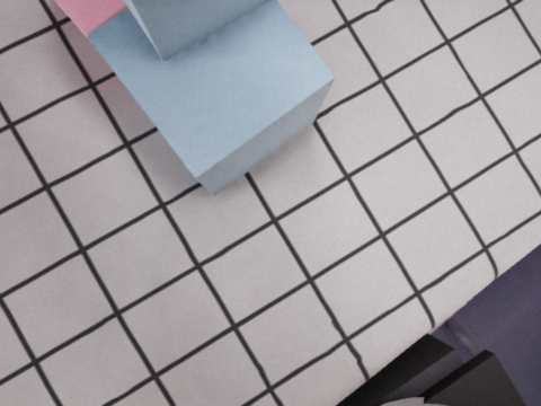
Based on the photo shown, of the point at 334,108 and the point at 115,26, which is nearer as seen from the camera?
the point at 115,26

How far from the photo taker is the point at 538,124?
237 millimetres

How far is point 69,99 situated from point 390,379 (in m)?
0.240

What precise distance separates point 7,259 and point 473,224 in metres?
0.253

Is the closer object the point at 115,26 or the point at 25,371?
the point at 115,26

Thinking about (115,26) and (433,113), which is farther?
(433,113)

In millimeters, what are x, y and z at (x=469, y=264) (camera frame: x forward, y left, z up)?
(230, -114, -35)

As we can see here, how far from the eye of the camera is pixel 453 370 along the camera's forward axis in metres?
0.228

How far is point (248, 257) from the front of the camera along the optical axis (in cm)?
22.7

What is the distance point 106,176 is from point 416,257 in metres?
0.176

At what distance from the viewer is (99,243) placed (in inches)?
8.86

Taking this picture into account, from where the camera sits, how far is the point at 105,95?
23.2 centimetres

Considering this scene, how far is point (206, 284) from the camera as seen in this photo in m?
0.225

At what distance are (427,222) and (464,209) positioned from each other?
0.024 metres

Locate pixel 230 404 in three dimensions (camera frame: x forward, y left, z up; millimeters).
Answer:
(221, 21, -107)

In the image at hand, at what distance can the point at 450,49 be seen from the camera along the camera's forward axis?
0.787ft

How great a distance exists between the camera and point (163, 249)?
0.226m
